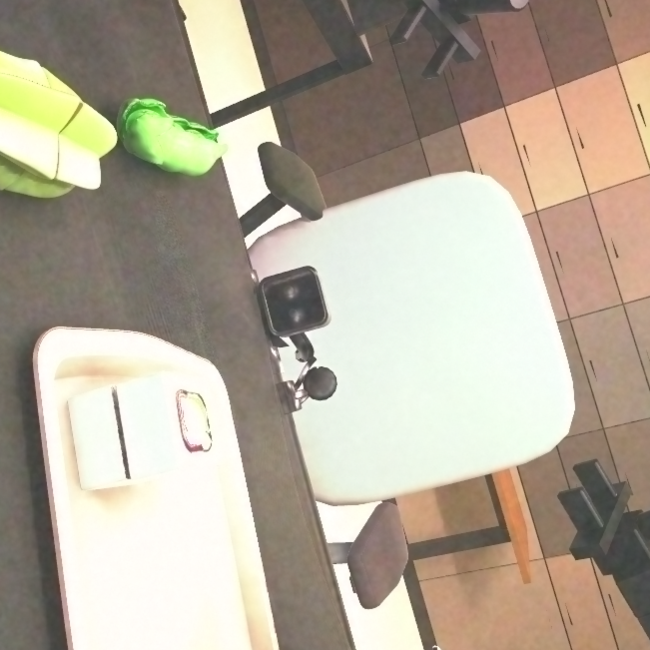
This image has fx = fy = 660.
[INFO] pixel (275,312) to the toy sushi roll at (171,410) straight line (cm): 25.4
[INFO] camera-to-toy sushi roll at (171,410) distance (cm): 24.2
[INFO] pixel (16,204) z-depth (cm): 26.7
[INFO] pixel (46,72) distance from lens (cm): 25.9
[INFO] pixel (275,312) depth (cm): 49.2
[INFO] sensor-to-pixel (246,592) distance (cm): 34.0
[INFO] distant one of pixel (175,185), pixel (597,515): pixel (597,515)
